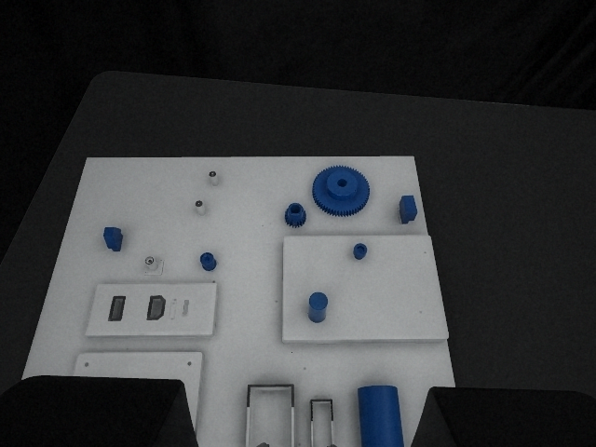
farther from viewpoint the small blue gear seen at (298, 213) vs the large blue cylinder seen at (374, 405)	The small blue gear.
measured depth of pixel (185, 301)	0.40 m.
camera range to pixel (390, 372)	0.38 m.
